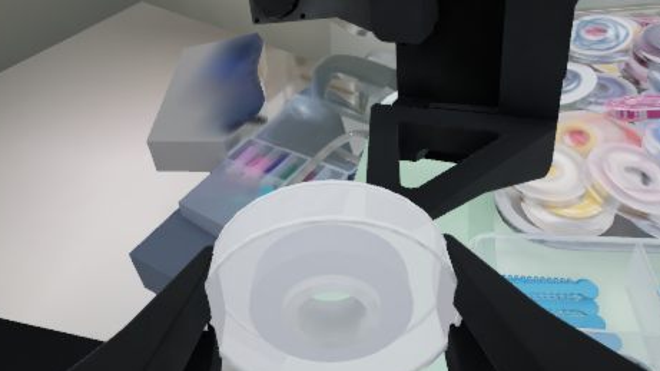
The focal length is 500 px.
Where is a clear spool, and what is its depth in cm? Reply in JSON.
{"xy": [268, 265], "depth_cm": 8.9}
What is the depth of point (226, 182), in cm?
100.0
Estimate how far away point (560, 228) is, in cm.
31.0
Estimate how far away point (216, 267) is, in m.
0.09
